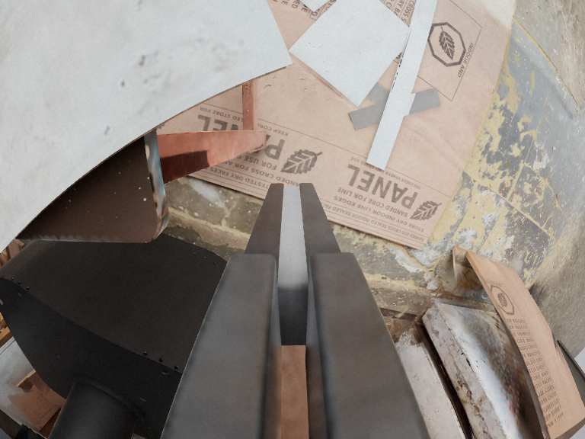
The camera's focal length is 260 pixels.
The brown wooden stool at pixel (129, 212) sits 0.104 m from the camera.
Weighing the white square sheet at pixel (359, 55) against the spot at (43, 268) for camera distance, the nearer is the spot at (43, 268).
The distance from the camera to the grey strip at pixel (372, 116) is 0.524 m.
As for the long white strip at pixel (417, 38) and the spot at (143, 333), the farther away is the long white strip at pixel (417, 38).
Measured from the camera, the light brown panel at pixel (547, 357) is 0.395 m away.
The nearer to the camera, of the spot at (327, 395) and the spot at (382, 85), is the spot at (327, 395).
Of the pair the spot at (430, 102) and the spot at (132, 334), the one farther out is the spot at (430, 102).
